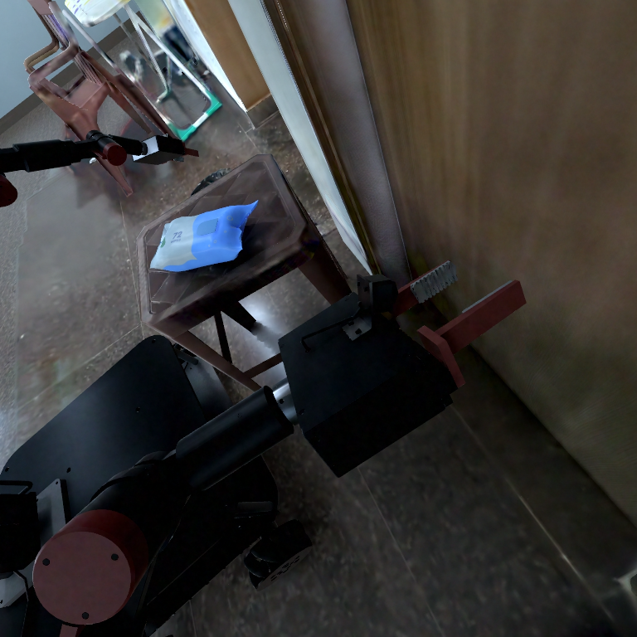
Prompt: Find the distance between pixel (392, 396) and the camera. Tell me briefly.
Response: The distance from the camera to pixel (392, 396) is 196 mm.

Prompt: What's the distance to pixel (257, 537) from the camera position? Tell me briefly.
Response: The camera is separated from pixel (257, 537) by 746 mm.

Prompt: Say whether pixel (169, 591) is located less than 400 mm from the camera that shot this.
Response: no

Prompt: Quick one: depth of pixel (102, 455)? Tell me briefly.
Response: From the lens, pixel (102, 455) is about 787 mm away.

